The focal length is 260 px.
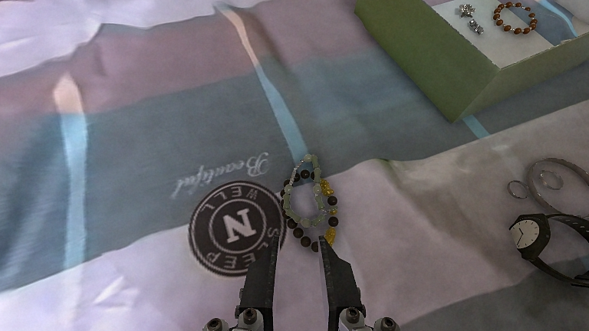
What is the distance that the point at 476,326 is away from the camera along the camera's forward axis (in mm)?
198

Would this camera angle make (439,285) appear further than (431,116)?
No

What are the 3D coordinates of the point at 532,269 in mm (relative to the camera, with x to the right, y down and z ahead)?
(184, 80, 204)

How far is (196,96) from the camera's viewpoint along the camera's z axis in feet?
0.96

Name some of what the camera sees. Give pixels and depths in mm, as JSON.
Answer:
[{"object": "brown bead bracelet", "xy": [505, 28], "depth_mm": 339}, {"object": "black band watch", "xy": [537, 226], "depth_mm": 207}, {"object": "silver bangle", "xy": [569, 164], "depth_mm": 255}, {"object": "green bead bracelet", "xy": [319, 201], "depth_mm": 229}]

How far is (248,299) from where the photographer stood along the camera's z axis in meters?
0.11

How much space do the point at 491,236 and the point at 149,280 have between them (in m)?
0.28

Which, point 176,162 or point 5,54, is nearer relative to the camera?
point 176,162

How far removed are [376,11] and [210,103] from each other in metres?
0.22

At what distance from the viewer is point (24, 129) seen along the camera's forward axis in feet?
0.86

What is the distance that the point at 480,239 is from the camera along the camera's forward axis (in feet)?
0.69

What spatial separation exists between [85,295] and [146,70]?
0.757ft

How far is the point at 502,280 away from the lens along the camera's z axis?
201mm

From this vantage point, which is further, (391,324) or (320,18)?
(320,18)

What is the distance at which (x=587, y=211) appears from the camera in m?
0.24

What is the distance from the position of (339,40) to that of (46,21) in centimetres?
38.0

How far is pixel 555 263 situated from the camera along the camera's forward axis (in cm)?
21.1

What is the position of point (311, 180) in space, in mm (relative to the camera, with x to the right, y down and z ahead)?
(16, 14, 251)
